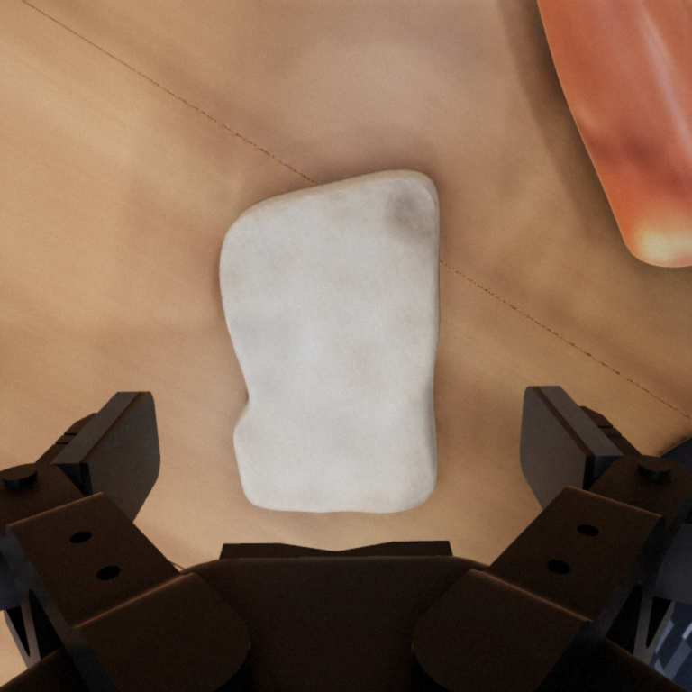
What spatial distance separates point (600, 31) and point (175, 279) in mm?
144

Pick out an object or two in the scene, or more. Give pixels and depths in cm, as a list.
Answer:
- white block (290, 305): 18.6 cm

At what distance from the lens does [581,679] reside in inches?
2.43

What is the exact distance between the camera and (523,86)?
0.631ft

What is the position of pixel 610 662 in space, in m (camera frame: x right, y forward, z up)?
(0.027, 0.064, -0.032)

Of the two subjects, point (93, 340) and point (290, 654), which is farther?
point (93, 340)

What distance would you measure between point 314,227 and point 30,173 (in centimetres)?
9.5

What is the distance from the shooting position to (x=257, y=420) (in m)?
0.197

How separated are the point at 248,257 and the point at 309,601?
4.90 inches

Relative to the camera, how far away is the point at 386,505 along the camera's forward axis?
206 millimetres

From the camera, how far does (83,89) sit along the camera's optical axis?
191mm

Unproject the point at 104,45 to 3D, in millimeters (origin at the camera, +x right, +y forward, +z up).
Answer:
(-72, 187, 90)

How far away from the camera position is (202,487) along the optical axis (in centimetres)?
23.2

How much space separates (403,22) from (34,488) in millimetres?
163

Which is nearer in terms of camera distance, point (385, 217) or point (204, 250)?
point (385, 217)

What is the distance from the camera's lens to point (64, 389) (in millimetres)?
220

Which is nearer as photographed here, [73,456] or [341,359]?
[73,456]

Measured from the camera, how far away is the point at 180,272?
208 millimetres
